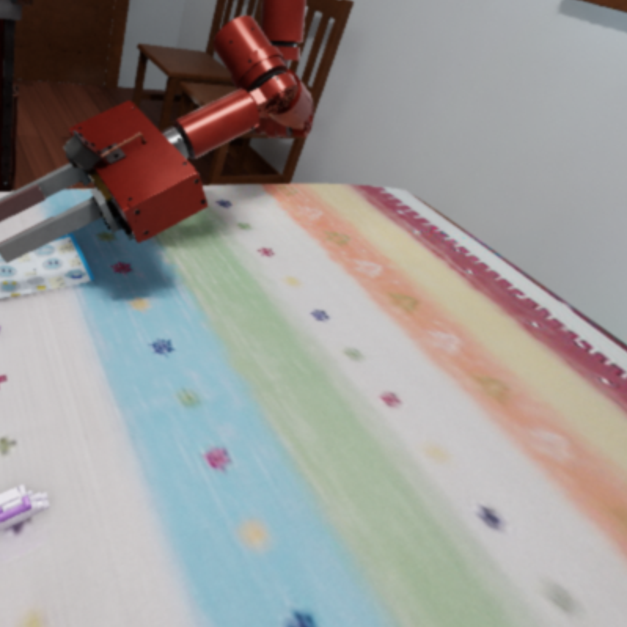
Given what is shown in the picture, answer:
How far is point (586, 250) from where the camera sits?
149.4cm

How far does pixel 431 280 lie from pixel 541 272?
97.7 cm

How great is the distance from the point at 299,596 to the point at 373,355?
26.0 centimetres

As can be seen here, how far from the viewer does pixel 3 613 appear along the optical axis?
29.3 centimetres

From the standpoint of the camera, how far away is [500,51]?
151.4 centimetres

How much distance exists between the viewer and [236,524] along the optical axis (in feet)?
1.267

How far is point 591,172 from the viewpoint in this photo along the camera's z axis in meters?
1.433

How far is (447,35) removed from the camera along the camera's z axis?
1.620 m

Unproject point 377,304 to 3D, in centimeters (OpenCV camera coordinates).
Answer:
(7.2, -2.2, 65.7)

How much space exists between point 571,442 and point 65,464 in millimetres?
482

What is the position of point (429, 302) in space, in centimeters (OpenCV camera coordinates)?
(14.2, -2.7, 70.2)

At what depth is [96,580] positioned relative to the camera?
324mm

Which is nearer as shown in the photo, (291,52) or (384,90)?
(291,52)

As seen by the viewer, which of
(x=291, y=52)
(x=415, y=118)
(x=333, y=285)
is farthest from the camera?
(x=415, y=118)

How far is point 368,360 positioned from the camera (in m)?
0.570

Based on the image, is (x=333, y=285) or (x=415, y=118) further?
(x=415, y=118)

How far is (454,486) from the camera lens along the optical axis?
490 mm

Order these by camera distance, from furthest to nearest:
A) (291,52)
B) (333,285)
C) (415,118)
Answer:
(415,118)
(291,52)
(333,285)

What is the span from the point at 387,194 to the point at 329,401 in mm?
543

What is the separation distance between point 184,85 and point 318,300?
175.7cm

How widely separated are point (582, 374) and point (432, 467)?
0.299 metres

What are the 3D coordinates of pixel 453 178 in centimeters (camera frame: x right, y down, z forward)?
(44.5, -47.2, 172.7)
